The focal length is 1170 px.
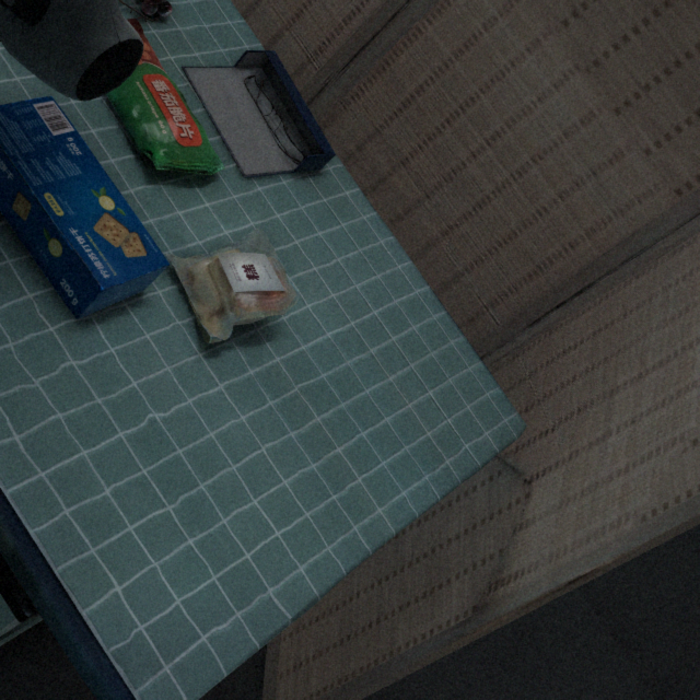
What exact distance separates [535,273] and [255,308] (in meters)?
0.657

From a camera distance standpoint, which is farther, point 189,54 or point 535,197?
point 535,197

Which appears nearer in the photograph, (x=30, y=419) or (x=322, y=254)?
(x=30, y=419)

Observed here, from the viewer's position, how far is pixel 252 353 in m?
1.221

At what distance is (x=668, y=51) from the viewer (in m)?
1.534

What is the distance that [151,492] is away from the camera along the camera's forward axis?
1.049 m

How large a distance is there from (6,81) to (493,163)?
2.502 feet

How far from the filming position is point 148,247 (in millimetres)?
1129

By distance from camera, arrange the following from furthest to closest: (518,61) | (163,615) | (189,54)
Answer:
(518,61) → (189,54) → (163,615)

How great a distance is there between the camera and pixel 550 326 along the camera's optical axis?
172.4cm

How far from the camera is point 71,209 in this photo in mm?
1091

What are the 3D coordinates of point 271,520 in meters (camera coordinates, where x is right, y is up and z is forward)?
(-0.075, -0.163, 1.122)

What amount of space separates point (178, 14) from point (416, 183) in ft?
1.619

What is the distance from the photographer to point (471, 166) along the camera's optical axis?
1732 mm

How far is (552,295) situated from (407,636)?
535mm

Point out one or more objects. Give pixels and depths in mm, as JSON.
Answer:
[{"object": "dark red grapes", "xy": [153, 6], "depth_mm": 1384}, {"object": "eyeglasses", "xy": [283, 139], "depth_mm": 1426}, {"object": "blue cookie box", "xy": [42, 206], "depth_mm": 1071}]

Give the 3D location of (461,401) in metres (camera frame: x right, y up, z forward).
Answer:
(0.133, -0.062, 1.403)

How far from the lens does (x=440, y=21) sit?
66.15 inches
